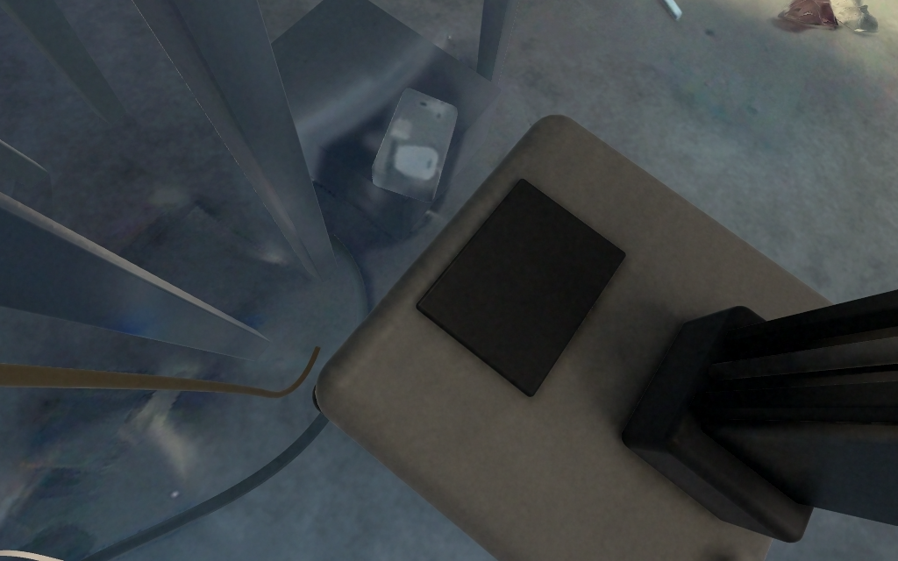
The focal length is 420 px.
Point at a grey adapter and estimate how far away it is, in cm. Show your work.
Pixel: (425, 137)
Opposite edges: (399, 193), (430, 96)
Span in pixels = sqrt((430 - 399)**2 + (193 - 96)**2) = 102 px
Real span ~ 13.3 cm
Depth = focal length * real span / span in pixels = 420 * 13.3 / 102 = 54.8 cm
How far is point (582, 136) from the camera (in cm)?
52.6
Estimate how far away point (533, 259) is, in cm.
46.0
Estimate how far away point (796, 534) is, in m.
0.333
